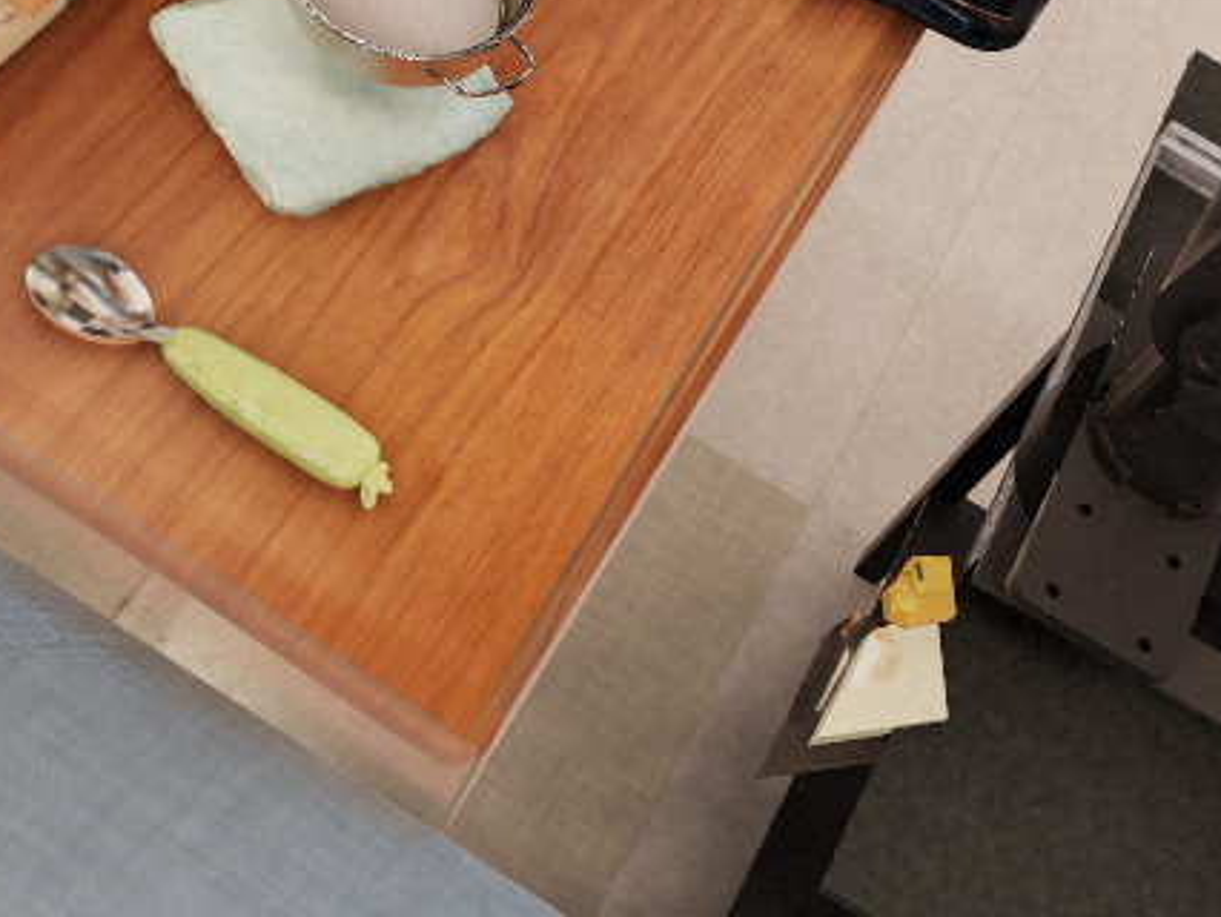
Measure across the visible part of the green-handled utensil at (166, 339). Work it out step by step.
Real size ≈ 14.8 cm
Opposite edges: (34, 261), (386, 469)
Size in the image = √((386 - 34)² + (469 - 261)²) = 409 px
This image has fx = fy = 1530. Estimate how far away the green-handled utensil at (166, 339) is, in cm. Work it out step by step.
Distance = focal length · real size / size in the image = 1530 · 14.8 / 409 = 55.4 cm
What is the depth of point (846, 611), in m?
1.340
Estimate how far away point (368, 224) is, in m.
0.605
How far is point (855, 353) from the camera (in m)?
1.476
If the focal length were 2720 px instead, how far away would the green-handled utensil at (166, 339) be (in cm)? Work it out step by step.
Distance = focal length · real size / size in the image = 2720 · 14.8 / 409 = 98.4 cm
